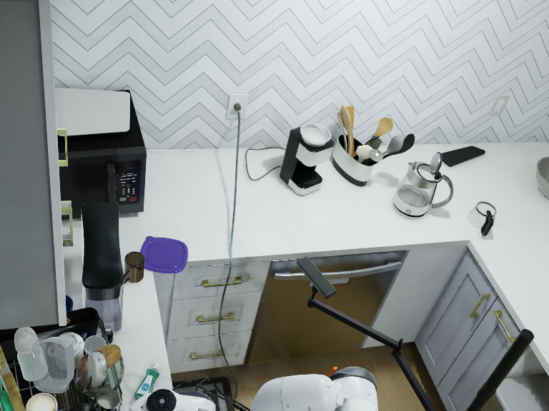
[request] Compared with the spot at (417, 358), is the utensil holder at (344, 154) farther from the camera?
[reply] Nope
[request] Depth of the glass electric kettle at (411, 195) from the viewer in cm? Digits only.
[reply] 277
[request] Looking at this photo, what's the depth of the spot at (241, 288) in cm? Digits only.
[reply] 268
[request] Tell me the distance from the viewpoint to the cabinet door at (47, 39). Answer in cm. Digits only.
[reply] 115
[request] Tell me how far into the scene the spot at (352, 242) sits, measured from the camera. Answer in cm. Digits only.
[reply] 268
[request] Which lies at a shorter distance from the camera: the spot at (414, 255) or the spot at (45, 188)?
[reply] spot at (45, 188)
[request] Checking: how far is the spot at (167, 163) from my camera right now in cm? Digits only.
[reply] 281
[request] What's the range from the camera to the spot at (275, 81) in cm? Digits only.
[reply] 275
